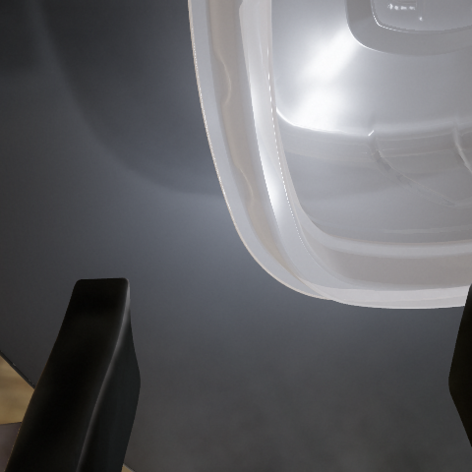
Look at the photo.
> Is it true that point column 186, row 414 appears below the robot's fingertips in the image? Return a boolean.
true
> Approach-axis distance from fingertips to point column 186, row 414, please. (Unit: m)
0.087
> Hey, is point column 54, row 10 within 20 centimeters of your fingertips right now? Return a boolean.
true
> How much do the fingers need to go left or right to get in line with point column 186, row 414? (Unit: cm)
left 2.8
